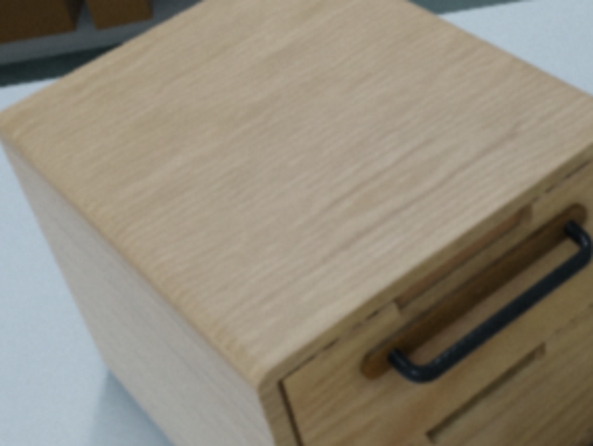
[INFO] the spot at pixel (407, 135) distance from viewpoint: 85.5 cm
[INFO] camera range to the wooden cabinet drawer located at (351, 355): 75.8 cm
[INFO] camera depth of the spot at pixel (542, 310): 86.9 cm
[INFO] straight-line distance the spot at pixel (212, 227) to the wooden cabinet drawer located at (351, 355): 14.2 cm
